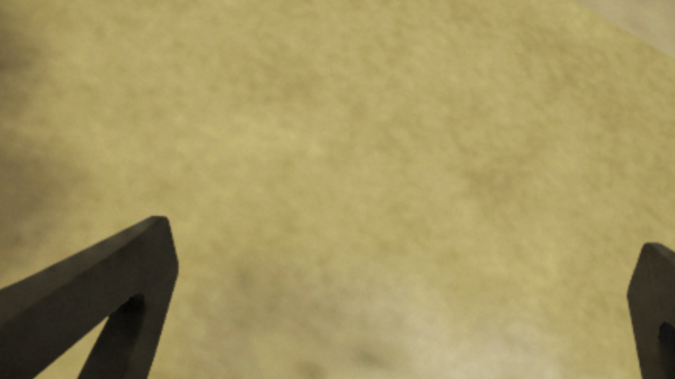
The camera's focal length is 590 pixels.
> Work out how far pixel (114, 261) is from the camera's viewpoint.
9.6 centimeters.
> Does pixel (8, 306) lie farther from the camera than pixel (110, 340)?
No.
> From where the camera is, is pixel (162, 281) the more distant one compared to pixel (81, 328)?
Yes.
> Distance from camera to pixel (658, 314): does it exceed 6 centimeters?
Yes.
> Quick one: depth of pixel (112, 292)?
9.7 centimeters.
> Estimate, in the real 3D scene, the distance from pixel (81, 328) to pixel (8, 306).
1.3 centimeters.
